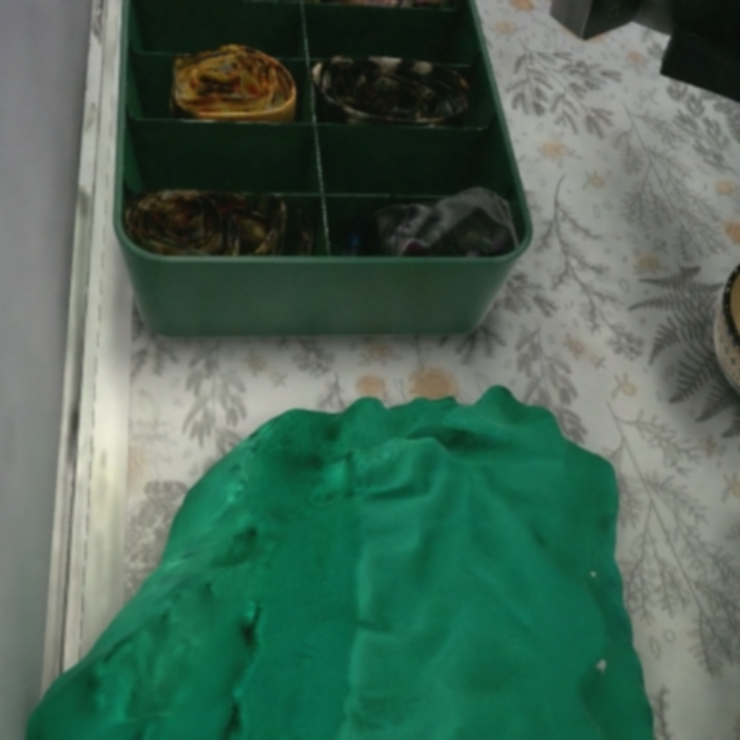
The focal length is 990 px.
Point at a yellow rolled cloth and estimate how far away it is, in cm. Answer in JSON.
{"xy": [258, 90], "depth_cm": 63.5}
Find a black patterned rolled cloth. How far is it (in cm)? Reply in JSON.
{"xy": [393, 100], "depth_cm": 64.5}
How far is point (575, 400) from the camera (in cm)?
61.1
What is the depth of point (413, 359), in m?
0.611
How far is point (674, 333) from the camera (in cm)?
65.1
